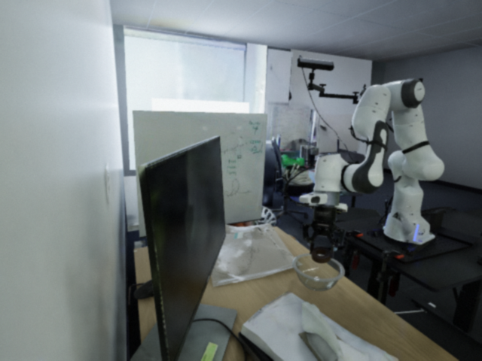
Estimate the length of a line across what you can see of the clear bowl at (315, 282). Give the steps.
Actual size ≈ 15.7 cm
Opposite edges: (293, 267), (341, 278)
Size in pixels = √((341 - 293)² + (278 - 267)²) = 49 px
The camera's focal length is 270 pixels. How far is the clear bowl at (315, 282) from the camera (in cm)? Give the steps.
Distance from the camera = focal length × actual size / size in pixels = 270 × 15.7 / 49 = 86.5 cm
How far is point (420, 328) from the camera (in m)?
1.736
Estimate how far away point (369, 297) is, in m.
0.914
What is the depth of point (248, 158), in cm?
152.2
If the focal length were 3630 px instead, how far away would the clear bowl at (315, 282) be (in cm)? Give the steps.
Distance from the camera = focal length × actual size / size in pixels = 3630 × 15.7 / 49 = 1163.1 cm
